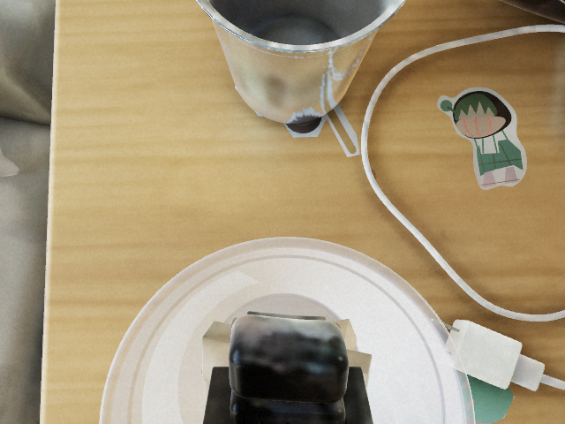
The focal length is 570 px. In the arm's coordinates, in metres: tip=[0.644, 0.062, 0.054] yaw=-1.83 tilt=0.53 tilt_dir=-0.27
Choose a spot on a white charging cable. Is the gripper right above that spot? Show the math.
White charging cable: pixel (503, 311)
Going straight down, the gripper lands at: (283, 357)
Offset right in the picture ~ 0.116 m
Offset up in the picture ~ 0.019 m
Picture right, in the arm's axes = (cos(yaw), sin(yaw)) = (cos(-1.83), sin(-1.83)) = (-0.256, -0.967)
Picture up, in the arm's axes = (-sin(yaw), cos(yaw)) = (0.967, -0.256)
Move = offset right * picture right + offset up * picture up = 0.116 * (-0.256, -0.967) + 0.019 * (0.967, -0.256) = (-0.011, -0.117) m
Goal = tip + move = (0.644, 0.062) + (-0.011, -0.117) = (0.633, -0.055) m
Distance to move = sqrt((-0.011)**2 + (-0.117)**2) = 0.118 m
Lined up (within 0.02 m)? 0.118 >= 0.02, so no
